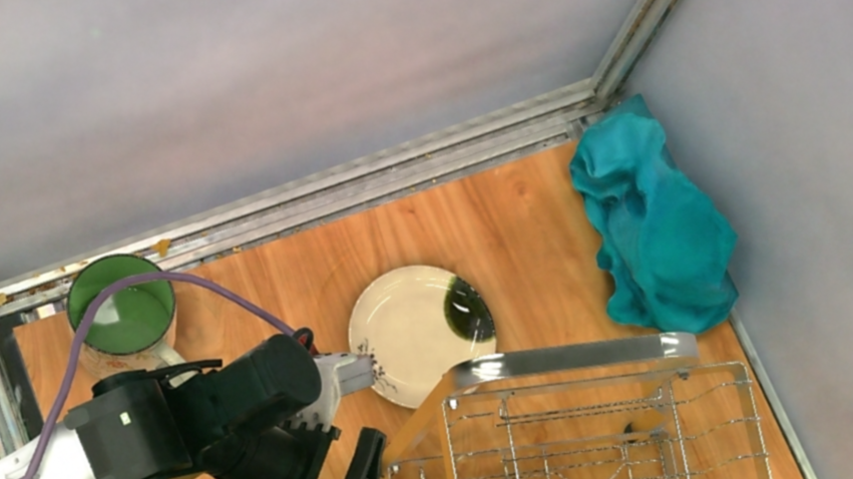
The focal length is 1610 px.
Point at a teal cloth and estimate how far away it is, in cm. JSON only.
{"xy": [640, 247], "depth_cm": 161.4}
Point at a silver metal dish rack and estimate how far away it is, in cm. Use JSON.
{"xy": [497, 368], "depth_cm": 121.7}
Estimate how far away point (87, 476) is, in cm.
110.7
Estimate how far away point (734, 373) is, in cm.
131.0
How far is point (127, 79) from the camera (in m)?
1.350
